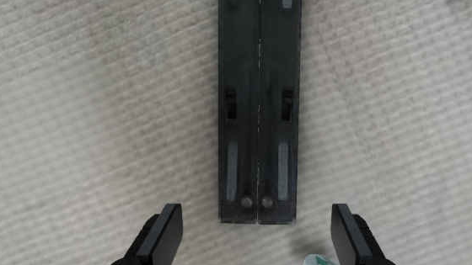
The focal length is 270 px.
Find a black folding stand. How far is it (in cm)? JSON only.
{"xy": [280, 1], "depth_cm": 19.3}
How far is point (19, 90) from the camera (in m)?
0.21
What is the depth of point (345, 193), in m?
0.22
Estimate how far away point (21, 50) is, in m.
0.21
